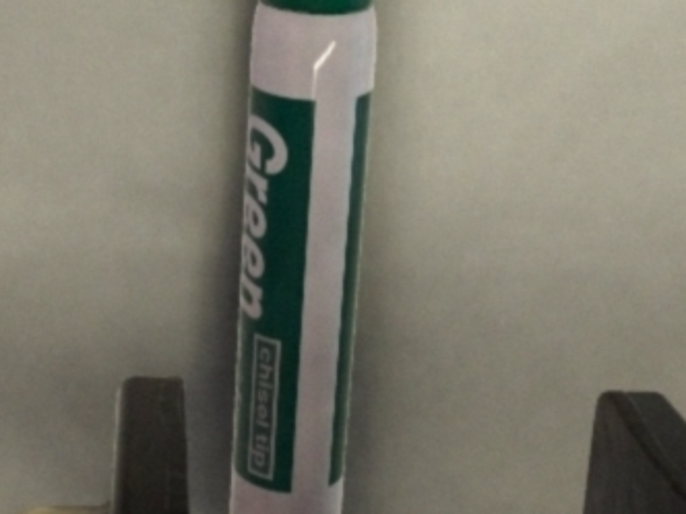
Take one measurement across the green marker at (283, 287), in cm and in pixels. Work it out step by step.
Real size ≈ 1.8 cm
Endpoints: (240, 285), (357, 291)
Size in the image = √((357 - 240)² + (291 - 285)²) = 117 px
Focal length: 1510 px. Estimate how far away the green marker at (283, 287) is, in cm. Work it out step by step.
Depth = focal length · real size / size in the image = 1510 · 1.8 / 117 = 23.2 cm
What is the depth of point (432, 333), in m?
0.246
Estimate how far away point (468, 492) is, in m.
0.256
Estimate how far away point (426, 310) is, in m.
0.244
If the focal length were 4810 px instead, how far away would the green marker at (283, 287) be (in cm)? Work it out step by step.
Depth = focal length · real size / size in the image = 4810 · 1.8 / 117 = 74.0 cm
